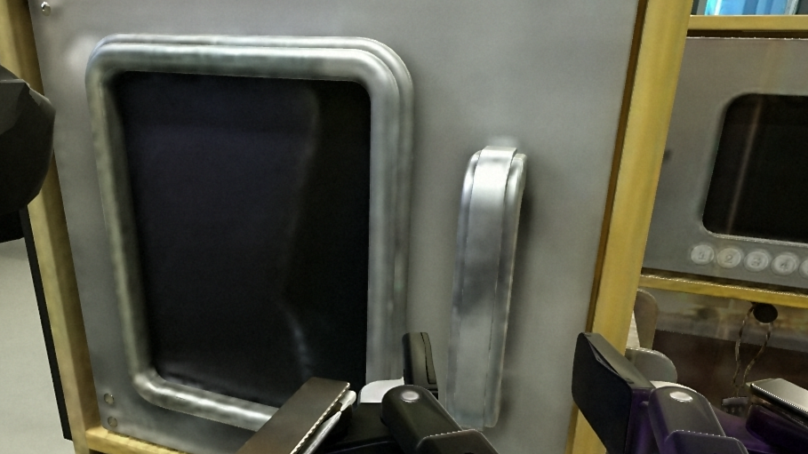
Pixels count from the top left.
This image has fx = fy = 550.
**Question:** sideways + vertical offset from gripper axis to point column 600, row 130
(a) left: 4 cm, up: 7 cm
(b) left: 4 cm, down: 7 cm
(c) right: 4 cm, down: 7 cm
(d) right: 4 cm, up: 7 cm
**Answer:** d

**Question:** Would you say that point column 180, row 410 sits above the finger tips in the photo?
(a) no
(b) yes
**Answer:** a

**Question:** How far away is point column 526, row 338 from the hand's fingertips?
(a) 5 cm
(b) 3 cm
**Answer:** a

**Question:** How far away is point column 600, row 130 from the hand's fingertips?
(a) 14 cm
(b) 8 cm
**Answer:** b

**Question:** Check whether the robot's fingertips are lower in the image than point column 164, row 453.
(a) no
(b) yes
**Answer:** a

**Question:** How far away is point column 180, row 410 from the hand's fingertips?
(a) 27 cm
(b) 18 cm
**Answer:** b

